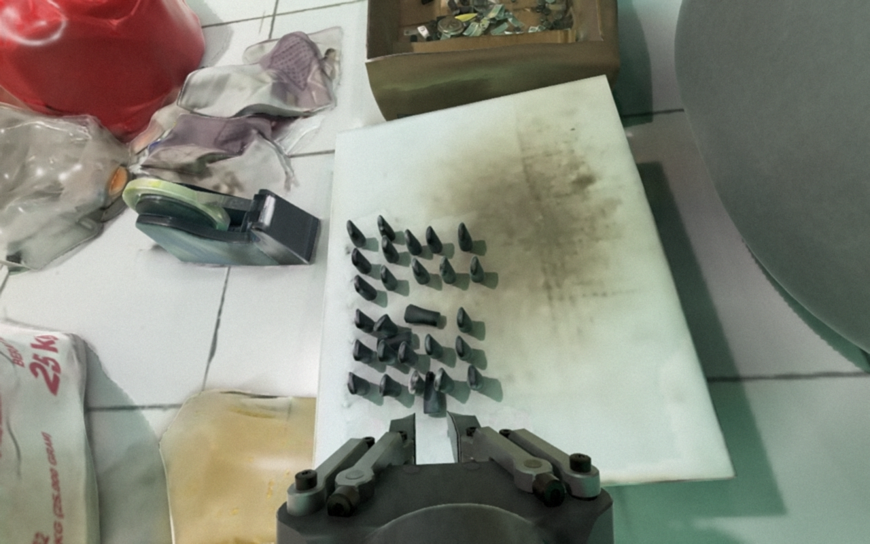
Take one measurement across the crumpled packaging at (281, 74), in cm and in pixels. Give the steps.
Real span ≈ 21.6 cm
Edge pixels: (181, 88), (341, 67)
Span in the image = √((341 - 181)² + (88 - 67)²) = 161 px
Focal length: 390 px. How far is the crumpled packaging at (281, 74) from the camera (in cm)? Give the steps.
Distance = focal length · real span / span in the image = 390 · 21.6 / 161 = 52.3 cm
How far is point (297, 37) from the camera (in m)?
0.57
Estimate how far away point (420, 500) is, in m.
0.11
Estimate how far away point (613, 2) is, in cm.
41.4
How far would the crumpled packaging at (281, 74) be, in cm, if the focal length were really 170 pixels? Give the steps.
Distance = focal length · real span / span in the image = 170 · 21.6 / 161 = 22.8 cm
